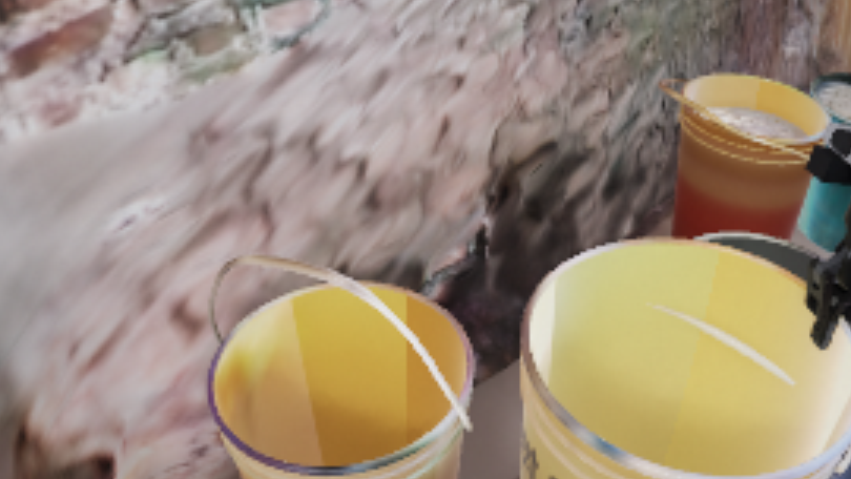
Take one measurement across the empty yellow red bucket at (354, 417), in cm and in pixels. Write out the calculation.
Real size ≈ 30.0 cm
Edge pixels: (208, 386), (468, 399)
Apparent size = √((468 - 208)² + (399 - 386)²) = 260 px
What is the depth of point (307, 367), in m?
1.04
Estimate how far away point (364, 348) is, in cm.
103.7
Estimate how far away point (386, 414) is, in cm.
110.5
